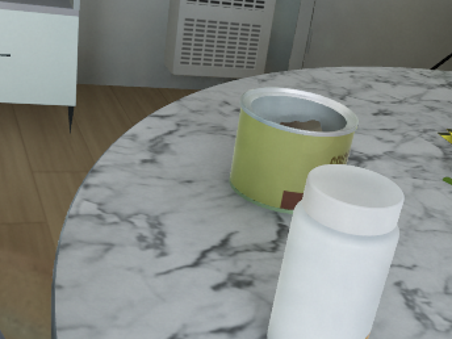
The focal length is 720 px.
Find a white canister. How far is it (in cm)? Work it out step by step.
Pixel: (334, 271)
Edge pixels: (278, 279), (378, 305)
Apparent size = √((378 - 278)² + (305 - 279)²) = 103 px
Physical size ≈ 5.0 cm
Depth = focal length × physical size / apparent size = 720 × 5.0 / 103 = 35.0 cm
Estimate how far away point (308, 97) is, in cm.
54.3
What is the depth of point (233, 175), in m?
0.522
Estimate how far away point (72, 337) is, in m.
0.351
